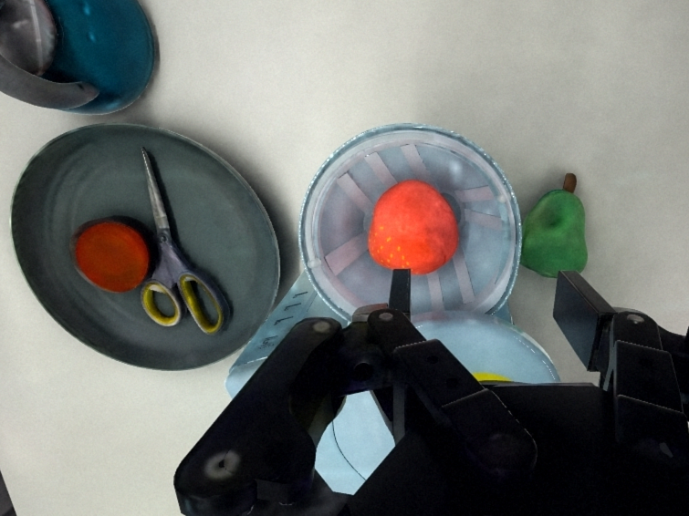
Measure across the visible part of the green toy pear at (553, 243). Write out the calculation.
Physical span ≈ 7.8 cm
Edges: (553, 190), (553, 278)
Apparent span = 278 − 190 = 88 px
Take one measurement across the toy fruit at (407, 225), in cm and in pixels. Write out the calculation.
Physical span ≈ 4.7 cm
Edges: (373, 218), (458, 236)
Apparent span = √((458 − 373)² + (236 − 218)²) = 87 px
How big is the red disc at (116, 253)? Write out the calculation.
Physical span ≈ 8.0 cm
Edges: (70, 255), (154, 252)
Apparent span = √((154 − 70)² + (255 − 252)²) = 84 px
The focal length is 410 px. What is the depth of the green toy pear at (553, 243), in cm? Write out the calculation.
Distance from the camera = focal length × physical span ÷ apparent span = 410 × 7.8 ÷ 88 = 36.3 cm
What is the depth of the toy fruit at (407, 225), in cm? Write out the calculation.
Distance from the camera = focal length × physical span ÷ apparent span = 410 × 4.7 ÷ 87 = 22.1 cm
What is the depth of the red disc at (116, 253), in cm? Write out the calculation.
Distance from the camera = focal length × physical span ÷ apparent span = 410 × 8.0 ÷ 84 = 39.0 cm
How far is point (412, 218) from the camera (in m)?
0.207
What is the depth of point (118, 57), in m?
0.333
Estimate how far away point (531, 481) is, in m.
0.068
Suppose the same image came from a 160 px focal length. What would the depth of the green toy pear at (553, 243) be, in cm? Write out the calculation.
Distance from the camera = focal length × physical span ÷ apparent span = 160 × 7.8 ÷ 88 = 14.2 cm
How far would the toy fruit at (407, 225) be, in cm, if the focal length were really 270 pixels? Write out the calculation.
Distance from the camera = focal length × physical span ÷ apparent span = 270 × 4.7 ÷ 87 = 14.6 cm
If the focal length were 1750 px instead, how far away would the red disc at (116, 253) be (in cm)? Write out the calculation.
Distance from the camera = focal length × physical span ÷ apparent span = 1750 × 8.0 ÷ 84 = 166.7 cm
